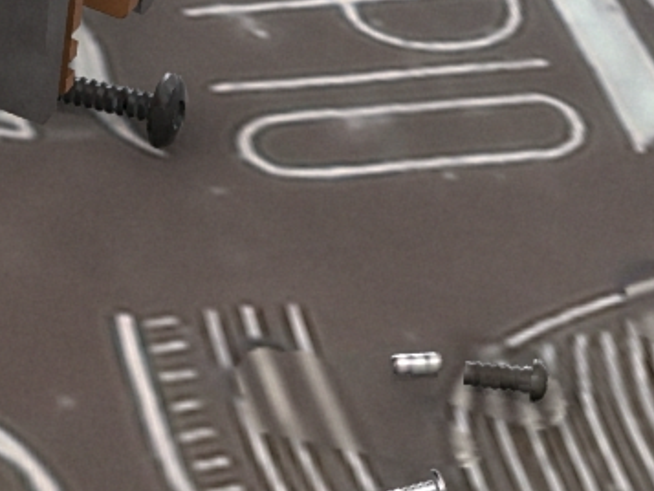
### i need the depth for the spot at pixel [334, 482]
[cm] No need to be exact.
30

### i need the depth for the black screw at [167, 127]
[cm] No need to be exact.
33

### i need the depth for the spot at pixel [239, 158]
[cm] No need to be exact.
34

